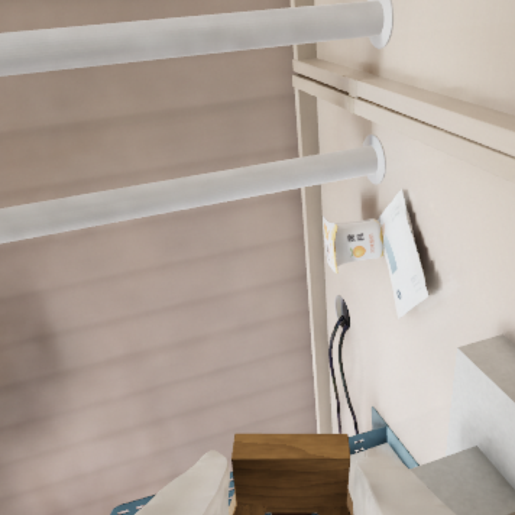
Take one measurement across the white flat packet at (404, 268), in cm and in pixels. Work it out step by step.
True span ≈ 11.9 cm
Edge pixels: (391, 202), (413, 307)
Span in pixels = sqrt((413 - 391)^2 + (307 - 202)^2) = 107 px
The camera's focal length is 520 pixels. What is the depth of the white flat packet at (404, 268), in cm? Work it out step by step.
Distance from the camera = focal length * true span / span in pixels = 520 * 11.9 / 107 = 57.8 cm
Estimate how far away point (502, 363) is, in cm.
41.7
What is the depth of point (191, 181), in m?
0.54
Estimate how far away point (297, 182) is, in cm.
57.7
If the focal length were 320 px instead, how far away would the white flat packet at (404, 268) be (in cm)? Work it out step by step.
Distance from the camera = focal length * true span / span in pixels = 320 * 11.9 / 107 = 35.6 cm
